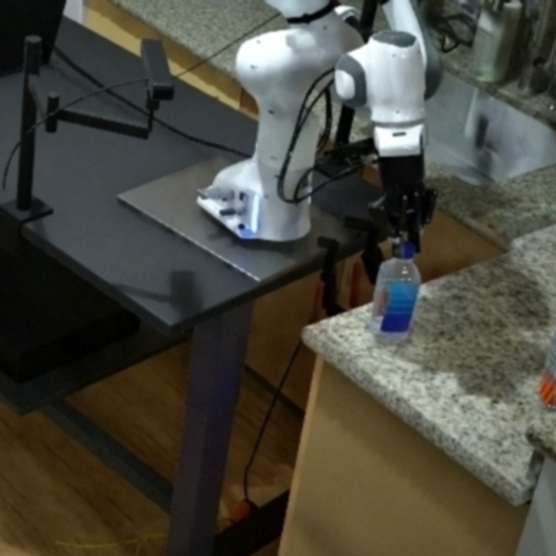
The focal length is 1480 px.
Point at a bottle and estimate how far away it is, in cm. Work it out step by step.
Position in the image: (492, 58)
Edges: (475, 35), (512, 44)
Apparent size = √((512 - 475)² + (44 - 35)²) = 38 px
Real size ≈ 8.7 cm
Distance from the camera = focal length · real size / apparent size = 1480 · 8.7 / 38 = 338.8 cm
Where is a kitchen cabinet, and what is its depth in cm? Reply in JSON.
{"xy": [316, 382], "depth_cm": 258.0}
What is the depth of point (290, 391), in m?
3.592
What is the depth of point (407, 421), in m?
2.379
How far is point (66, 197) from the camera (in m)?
2.862
